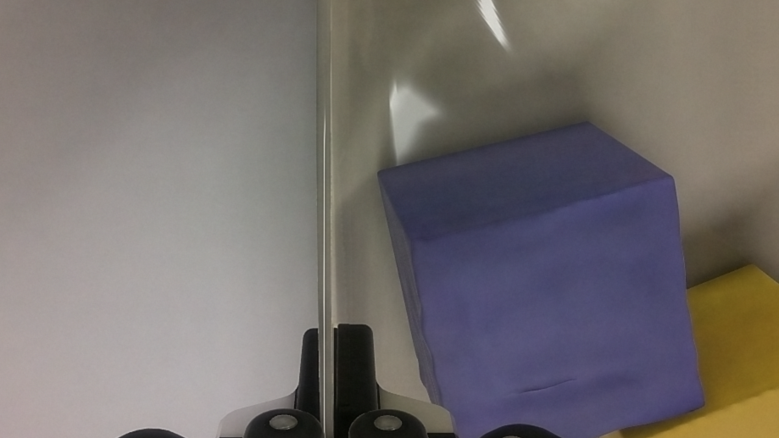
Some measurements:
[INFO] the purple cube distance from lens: 230 mm.
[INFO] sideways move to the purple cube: Right: 37 mm.
